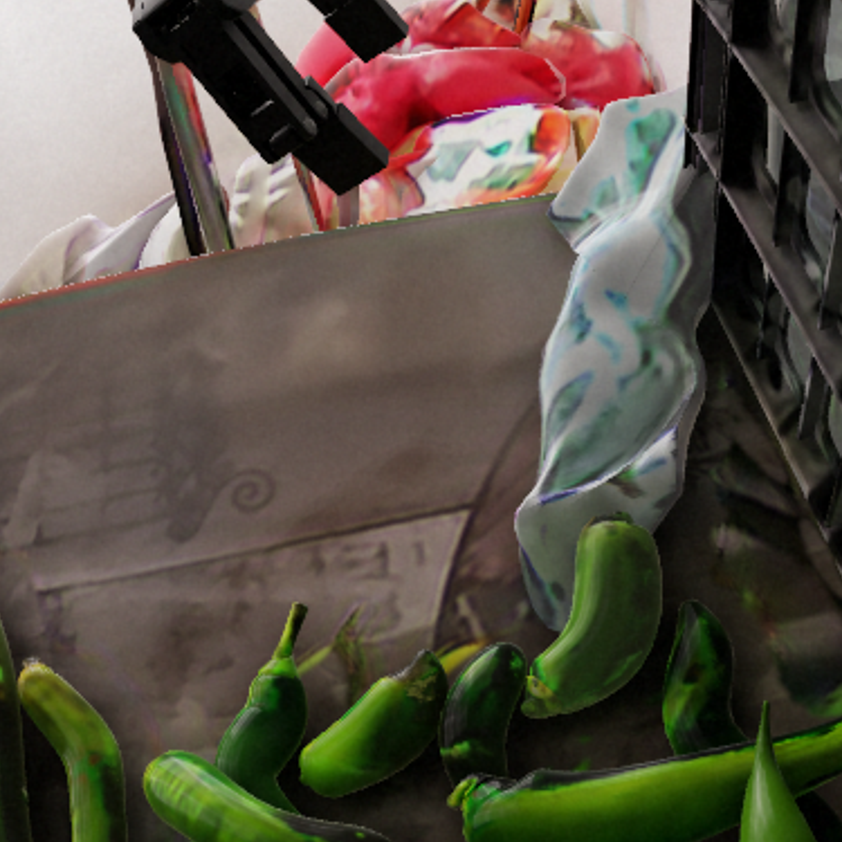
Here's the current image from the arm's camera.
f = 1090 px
Prompt: Measured side to side, is the green pepper near column 587, row 667 larger than 1 cm? Yes or no?
Response: Yes

Prompt: how big is the green pepper near column 587, row 667 lengthwise
No need to be exact.
Response: 6 cm

